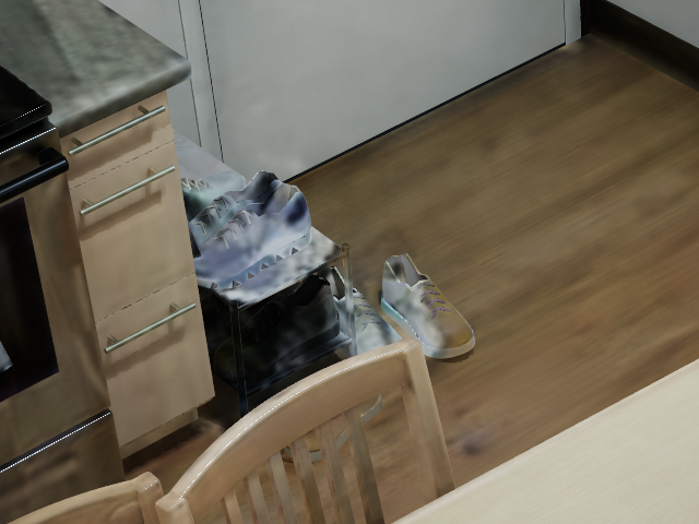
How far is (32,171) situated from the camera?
3.800m

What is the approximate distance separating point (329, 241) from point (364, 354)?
1.235 meters

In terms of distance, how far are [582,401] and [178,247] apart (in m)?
0.840

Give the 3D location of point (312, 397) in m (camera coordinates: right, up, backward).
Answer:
(-0.049, -0.183, -3.256)

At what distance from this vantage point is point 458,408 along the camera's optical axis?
14.945 ft

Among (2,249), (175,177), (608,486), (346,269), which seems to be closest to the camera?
(608,486)

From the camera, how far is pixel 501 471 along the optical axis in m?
3.242

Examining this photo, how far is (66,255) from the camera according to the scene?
3.984m

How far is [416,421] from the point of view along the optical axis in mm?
3364

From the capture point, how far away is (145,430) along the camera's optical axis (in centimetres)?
441.9

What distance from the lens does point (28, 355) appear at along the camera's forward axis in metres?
4.025

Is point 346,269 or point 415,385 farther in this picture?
point 346,269

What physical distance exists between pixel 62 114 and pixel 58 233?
0.643 feet

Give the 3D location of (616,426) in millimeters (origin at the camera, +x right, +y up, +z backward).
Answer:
(365, -224, -3295)

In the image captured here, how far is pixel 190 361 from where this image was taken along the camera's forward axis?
173.75 inches

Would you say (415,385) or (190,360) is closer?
(415,385)

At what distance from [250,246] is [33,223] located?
61.1 cm
